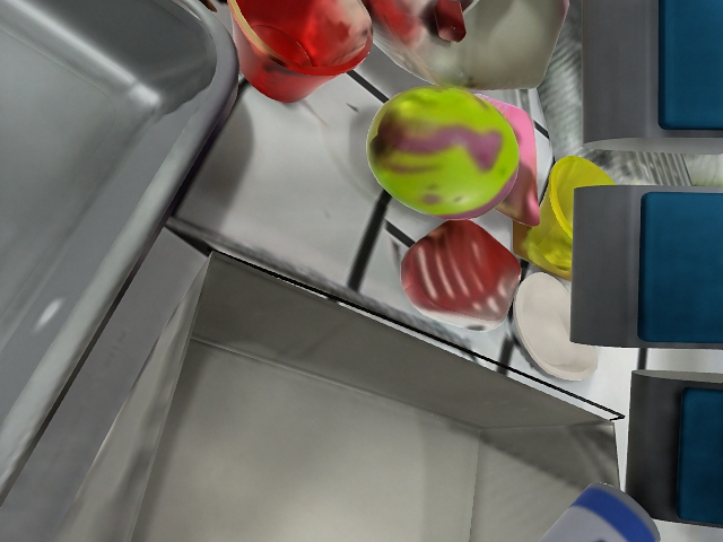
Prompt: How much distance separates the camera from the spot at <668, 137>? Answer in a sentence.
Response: It's roughly 11.0 centimetres from the lens.

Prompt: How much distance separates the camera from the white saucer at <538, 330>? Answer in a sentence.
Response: It's roughly 31.1 centimetres from the lens.

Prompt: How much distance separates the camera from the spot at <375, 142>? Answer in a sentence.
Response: It's roughly 28.0 centimetres from the lens.

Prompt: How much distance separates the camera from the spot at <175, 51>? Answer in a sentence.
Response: It's roughly 24.7 centimetres from the lens.

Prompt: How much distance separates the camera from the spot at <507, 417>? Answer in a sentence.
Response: It's roughly 25.7 centimetres from the lens.

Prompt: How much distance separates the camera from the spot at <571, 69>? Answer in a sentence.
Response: It's roughly 36.8 centimetres from the lens.

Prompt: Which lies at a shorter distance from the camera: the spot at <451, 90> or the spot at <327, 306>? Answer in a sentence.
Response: It's the spot at <327, 306>.

